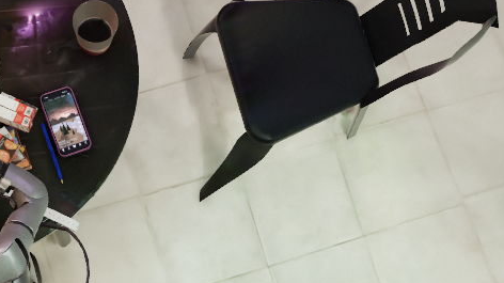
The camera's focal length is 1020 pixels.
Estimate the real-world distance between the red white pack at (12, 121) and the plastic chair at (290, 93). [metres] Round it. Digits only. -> 0.8
